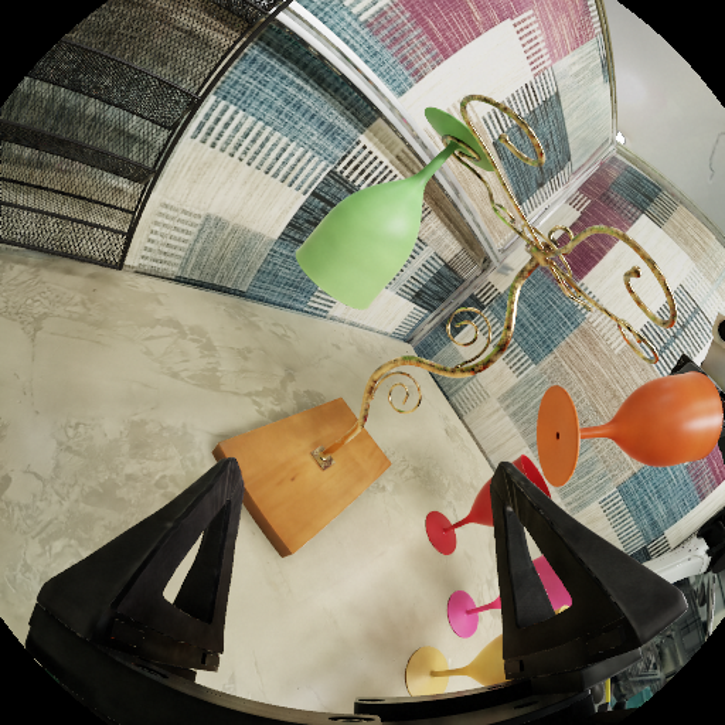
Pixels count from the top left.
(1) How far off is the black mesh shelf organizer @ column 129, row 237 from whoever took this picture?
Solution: About 19.3 cm.
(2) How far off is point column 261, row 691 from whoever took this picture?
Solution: About 12.2 cm.
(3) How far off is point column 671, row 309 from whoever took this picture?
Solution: About 8.0 cm.
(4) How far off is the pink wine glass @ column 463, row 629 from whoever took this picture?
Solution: About 27.5 cm.
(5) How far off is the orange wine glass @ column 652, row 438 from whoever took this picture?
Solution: About 14.9 cm.
